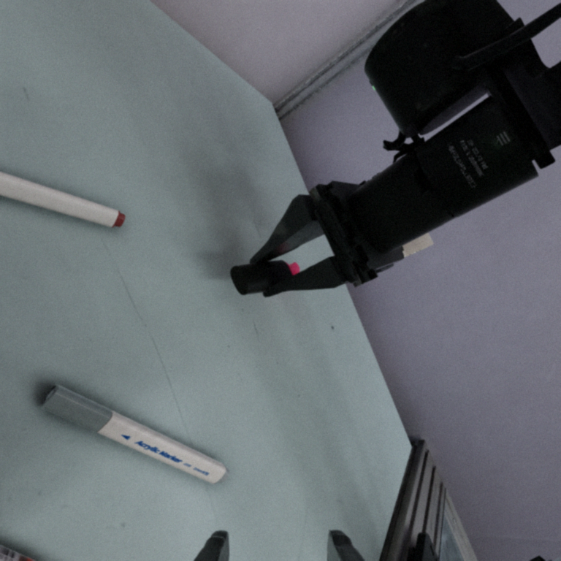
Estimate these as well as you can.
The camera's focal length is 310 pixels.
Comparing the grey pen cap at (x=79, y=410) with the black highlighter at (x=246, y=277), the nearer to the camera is the grey pen cap.
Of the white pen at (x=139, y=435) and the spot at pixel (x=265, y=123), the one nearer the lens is the white pen at (x=139, y=435).
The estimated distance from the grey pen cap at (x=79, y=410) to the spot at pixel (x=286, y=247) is 18.5 centimeters.
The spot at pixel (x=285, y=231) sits 24.9 centimeters from the camera.
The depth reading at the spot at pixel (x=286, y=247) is 27.6 centimeters.
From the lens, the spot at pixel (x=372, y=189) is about 22.7 centimeters away.
